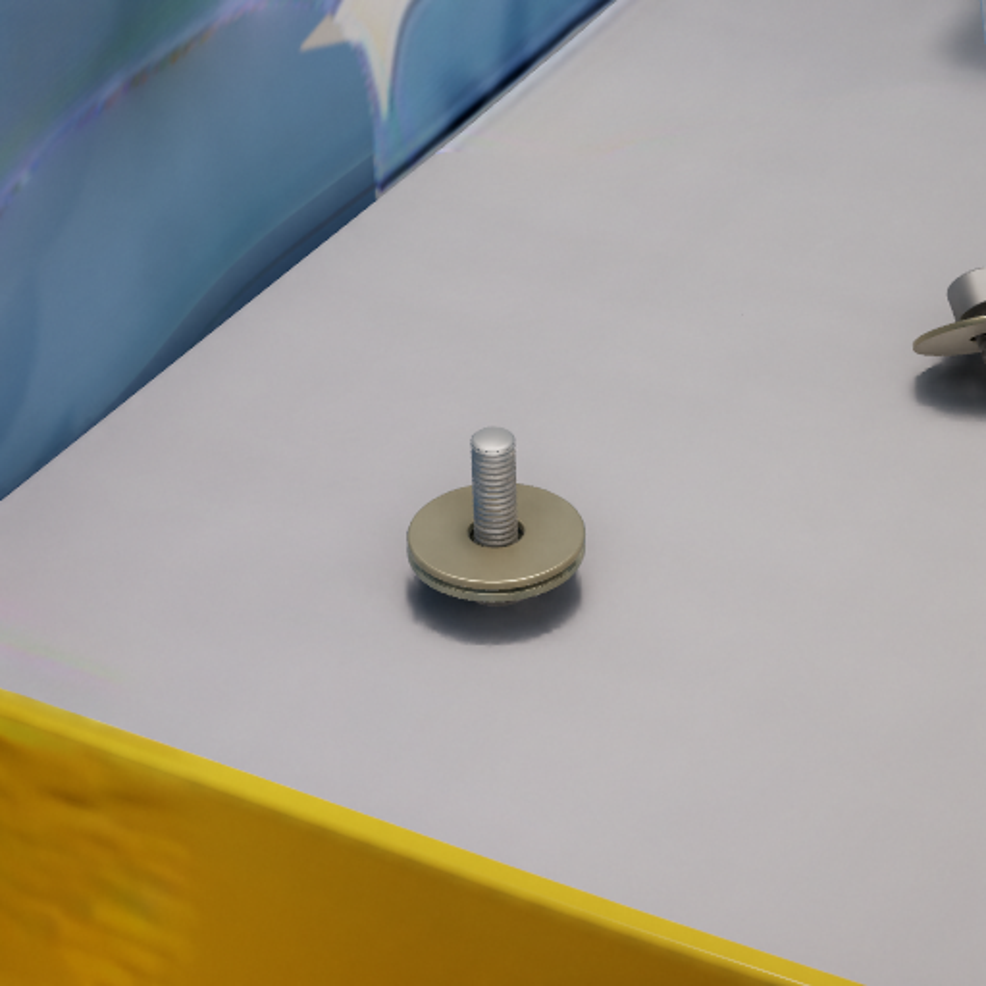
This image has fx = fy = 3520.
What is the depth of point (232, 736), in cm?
61.0
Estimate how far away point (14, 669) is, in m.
0.63
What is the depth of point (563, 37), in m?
0.86
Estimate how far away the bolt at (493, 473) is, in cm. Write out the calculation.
Physical span ≈ 2.3 cm
Opposite edges: (492, 426), (496, 546)
Span in pixels = √((496 - 492)² + (546 - 426)²) = 120 px
Depth = focal length · physical span / span in pixels = 3520 · 2.3 / 120 = 67.5 cm
